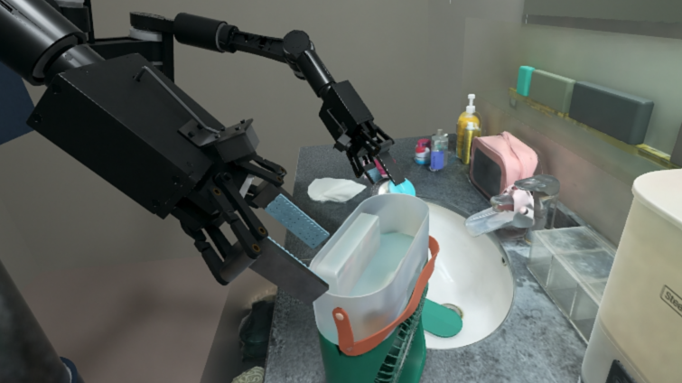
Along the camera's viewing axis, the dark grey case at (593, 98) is 66 cm out.
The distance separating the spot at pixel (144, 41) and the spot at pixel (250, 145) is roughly 75 cm.
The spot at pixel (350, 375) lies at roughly 38 cm from the camera.
